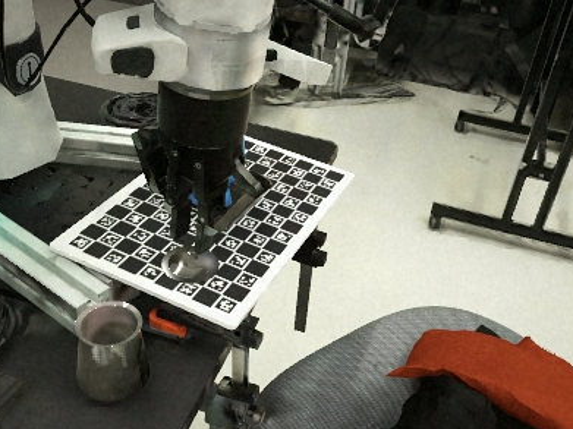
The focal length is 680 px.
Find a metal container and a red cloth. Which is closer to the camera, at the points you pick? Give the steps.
Metal container: pixel (119, 352), depth: about 55.7 cm
Red cloth: pixel (529, 390), depth: about 74.4 cm
Comparison: 55.7 < 74.4
Closer to the camera: metal container
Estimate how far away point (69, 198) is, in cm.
80.8
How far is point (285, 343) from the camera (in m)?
1.73
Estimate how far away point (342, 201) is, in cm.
228.8
